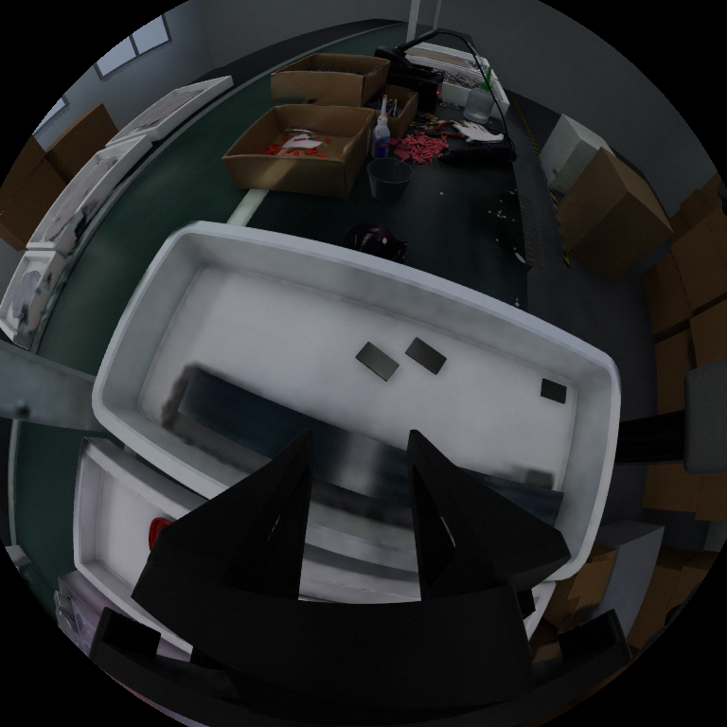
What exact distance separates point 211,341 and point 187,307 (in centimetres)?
4.5

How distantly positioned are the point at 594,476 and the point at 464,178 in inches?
18.65

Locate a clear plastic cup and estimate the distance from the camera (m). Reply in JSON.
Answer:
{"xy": [383, 182], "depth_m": 0.311}

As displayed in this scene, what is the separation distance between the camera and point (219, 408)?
0.17m

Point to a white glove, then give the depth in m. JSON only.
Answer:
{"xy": [471, 134], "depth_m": 0.423}

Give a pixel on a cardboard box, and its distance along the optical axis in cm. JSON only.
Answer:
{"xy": [354, 129], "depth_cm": 38.3}

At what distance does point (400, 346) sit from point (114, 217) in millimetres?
654

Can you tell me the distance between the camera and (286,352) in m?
0.20

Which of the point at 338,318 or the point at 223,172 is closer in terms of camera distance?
the point at 338,318

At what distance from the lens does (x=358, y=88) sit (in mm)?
312

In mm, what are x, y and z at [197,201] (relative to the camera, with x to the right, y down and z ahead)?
(-287, -281, 363)

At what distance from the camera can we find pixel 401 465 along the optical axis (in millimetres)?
161

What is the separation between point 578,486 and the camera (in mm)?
153

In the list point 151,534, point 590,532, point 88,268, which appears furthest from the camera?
point 88,268

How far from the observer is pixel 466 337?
20.1 cm

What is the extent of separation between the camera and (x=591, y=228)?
1.05 metres

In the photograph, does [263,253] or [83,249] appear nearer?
[263,253]

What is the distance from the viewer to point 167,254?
0.545ft

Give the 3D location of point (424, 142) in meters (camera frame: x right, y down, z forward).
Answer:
(0.118, -0.428, 0.410)

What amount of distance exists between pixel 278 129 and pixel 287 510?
1.981 feet

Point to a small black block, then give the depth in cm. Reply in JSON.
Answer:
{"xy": [419, 351], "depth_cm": 19.7}
